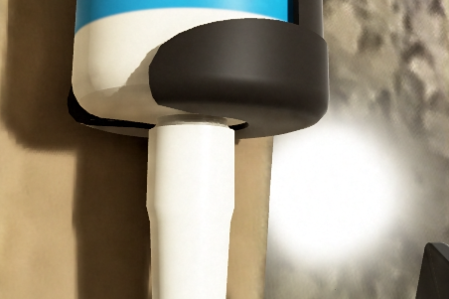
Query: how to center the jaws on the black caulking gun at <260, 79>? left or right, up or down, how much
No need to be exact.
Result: 0.01 m to the right; 0.03 m up
